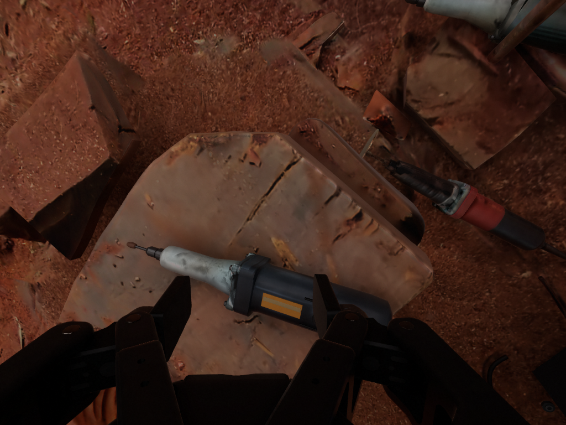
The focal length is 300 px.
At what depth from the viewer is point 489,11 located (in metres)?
0.417

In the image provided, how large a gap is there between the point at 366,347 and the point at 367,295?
0.812 ft

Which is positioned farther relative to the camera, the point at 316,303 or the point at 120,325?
the point at 316,303

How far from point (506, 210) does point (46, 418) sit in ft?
2.071

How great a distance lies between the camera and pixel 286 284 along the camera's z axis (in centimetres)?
33.9

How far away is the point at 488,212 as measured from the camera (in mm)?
506

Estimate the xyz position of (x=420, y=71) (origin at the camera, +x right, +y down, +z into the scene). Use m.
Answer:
(0.231, -0.237, 0.498)

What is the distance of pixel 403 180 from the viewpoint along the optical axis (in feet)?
1.674

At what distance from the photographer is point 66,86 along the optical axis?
2.018 ft

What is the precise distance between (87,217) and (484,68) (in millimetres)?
771

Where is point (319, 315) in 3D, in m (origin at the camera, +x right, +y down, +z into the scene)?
(0.017, 0.047, 0.135)

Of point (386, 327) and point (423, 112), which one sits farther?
point (423, 112)

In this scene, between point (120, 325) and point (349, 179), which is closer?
point (120, 325)

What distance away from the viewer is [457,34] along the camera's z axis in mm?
471

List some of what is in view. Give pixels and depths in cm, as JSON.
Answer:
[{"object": "brown pole", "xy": [527, 28], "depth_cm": 34.4}, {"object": "square block", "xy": [497, 112], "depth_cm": 47.0}, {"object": "brown slab", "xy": [395, 207], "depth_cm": 39.9}, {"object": "reddish-brown block", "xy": [43, 151], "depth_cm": 63.8}]

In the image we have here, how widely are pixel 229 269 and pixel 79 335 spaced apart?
0.840 ft

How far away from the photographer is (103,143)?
1.892 feet

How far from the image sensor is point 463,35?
0.468 m
